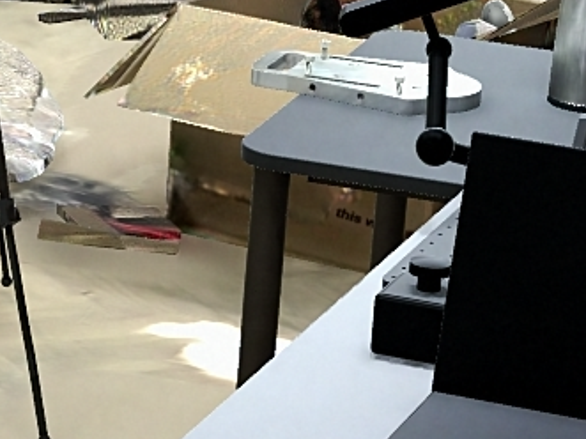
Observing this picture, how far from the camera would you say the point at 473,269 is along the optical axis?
2775 millimetres

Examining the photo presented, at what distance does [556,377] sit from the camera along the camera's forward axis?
9.033 ft

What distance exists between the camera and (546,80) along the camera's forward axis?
4103mm

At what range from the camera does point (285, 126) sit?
378.9cm

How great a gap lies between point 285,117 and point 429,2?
0.547m

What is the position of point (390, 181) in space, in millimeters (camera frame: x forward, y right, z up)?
(3635, 110, 43)

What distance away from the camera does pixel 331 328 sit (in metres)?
2.977

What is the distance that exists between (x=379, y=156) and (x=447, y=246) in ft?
1.678

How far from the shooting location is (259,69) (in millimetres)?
3954

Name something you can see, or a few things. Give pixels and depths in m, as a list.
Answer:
- silver metal pitcher [578,55]: 3.943 m

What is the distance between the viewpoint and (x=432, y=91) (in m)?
3.296

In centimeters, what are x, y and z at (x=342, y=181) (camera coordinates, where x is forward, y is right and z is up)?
(365.2, 5.6, 4.3)

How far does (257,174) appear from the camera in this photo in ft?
12.124
